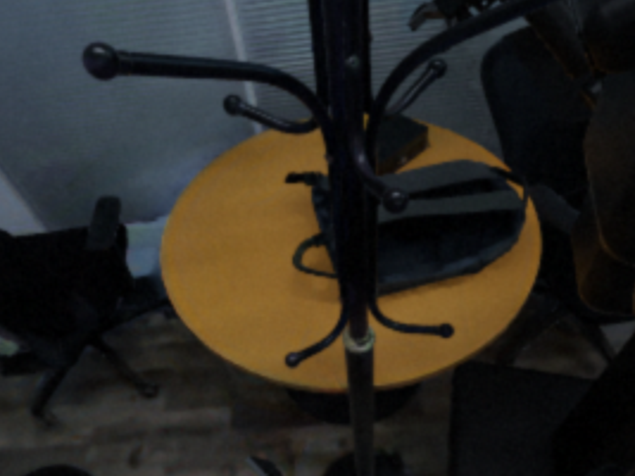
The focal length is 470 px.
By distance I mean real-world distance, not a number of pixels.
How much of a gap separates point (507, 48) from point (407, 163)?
45.8 cm

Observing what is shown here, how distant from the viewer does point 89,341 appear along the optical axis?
5.863 feet

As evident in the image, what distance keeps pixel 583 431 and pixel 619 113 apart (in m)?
0.866

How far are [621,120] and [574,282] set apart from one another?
951mm

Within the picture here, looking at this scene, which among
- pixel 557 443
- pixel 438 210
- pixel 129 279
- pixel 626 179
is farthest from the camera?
pixel 129 279

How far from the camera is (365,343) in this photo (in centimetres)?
73.7

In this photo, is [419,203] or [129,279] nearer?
[419,203]

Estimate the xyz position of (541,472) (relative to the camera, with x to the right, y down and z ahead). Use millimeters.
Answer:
(625, 657, 1268)

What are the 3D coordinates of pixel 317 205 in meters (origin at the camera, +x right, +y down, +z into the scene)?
(-0.001, -0.079, 1.199)

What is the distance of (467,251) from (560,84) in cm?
81.7

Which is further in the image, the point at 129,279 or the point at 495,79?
the point at 129,279

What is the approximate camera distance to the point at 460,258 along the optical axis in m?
1.075

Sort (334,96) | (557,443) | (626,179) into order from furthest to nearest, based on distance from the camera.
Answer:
(557,443) > (626,179) > (334,96)

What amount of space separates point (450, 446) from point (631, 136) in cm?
112.9

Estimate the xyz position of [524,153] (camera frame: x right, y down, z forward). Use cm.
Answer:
(66.9, -27.0, 153.8)

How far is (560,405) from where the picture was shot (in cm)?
139.1

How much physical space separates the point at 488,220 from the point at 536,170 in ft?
1.917

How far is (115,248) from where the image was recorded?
5.055 feet

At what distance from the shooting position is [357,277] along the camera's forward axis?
0.625 metres

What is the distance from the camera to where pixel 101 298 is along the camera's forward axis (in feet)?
5.044

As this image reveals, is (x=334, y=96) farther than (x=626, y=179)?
No

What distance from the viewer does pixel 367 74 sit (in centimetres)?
45.2

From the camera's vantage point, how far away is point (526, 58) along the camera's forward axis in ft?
4.875
